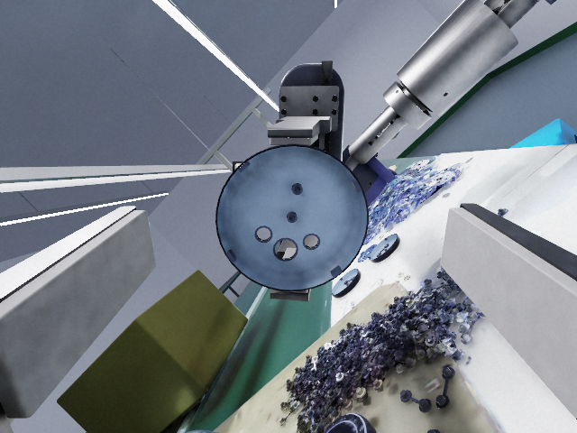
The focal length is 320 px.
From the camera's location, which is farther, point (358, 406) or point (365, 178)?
point (365, 178)

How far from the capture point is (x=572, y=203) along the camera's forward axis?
0.29 m

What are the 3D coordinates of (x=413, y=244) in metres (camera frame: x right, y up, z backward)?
(0.193, -0.042, -0.500)

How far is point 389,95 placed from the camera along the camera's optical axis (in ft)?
1.23

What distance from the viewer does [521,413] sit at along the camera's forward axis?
7.15 inches

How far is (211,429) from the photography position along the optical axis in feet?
1.86

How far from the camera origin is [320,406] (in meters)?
0.33

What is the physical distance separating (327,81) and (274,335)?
63.6 cm

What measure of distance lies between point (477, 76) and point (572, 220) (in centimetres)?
16.7

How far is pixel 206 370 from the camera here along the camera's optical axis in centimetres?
66.0

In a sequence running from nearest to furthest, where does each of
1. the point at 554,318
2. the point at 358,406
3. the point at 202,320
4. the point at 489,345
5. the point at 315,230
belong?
the point at 554,318
the point at 315,230
the point at 489,345
the point at 358,406
the point at 202,320

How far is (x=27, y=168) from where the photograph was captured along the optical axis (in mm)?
1086

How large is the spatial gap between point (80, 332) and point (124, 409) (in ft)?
2.55

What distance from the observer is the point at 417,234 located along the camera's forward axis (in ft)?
1.70

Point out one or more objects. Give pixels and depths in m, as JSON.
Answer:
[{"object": "round pale blue cover", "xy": [340, 287], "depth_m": 0.599}, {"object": "carton", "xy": [142, 363], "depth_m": 0.641}, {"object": "small dark connector", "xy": [443, 401], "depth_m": 0.214}]

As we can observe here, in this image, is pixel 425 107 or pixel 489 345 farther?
pixel 425 107

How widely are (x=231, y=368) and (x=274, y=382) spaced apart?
0.37m

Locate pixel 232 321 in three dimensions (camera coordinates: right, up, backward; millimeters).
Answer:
(-146, -273, -842)
